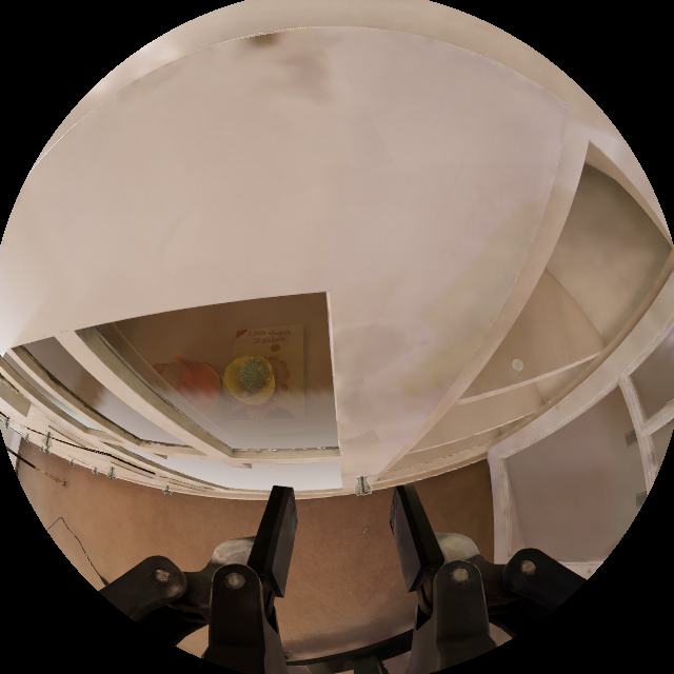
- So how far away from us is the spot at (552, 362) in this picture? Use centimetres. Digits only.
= 28.6
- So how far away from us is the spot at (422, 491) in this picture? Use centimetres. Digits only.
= 72.4
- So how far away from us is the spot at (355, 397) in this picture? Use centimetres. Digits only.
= 10.6
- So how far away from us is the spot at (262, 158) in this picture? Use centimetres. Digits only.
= 3.3
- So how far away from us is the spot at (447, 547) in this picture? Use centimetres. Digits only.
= 4.5
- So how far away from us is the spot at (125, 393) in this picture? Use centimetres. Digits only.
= 9.4
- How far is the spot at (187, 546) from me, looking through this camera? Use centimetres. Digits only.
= 55.3
